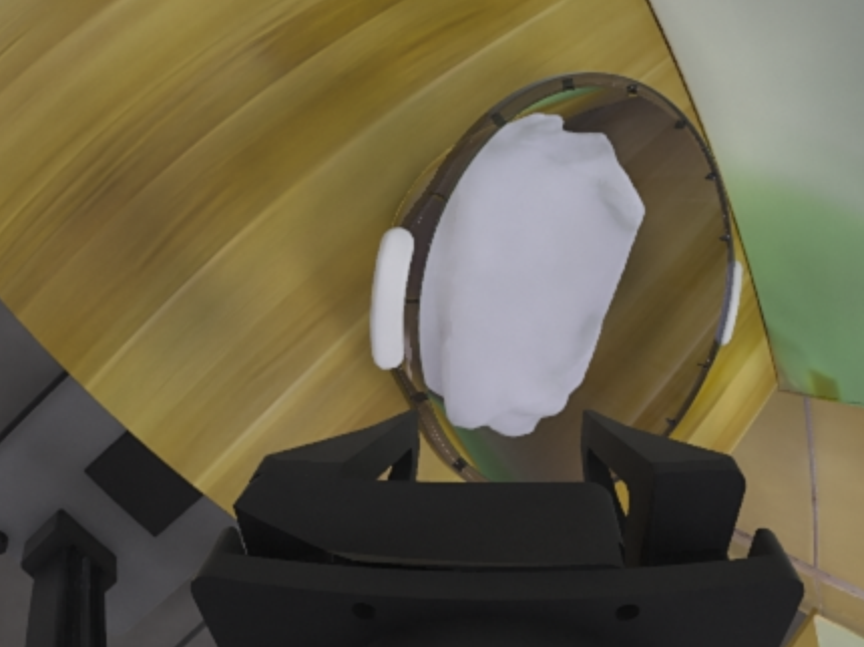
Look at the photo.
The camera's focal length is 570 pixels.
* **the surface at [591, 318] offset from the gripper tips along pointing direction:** 358 mm
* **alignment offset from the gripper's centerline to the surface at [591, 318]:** 87 mm right, 96 mm down
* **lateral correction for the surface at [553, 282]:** right
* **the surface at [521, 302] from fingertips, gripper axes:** 16 mm right, 63 mm down, 309 mm forward
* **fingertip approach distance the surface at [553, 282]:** 333 mm
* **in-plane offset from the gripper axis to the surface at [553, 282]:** 46 mm right, 52 mm down
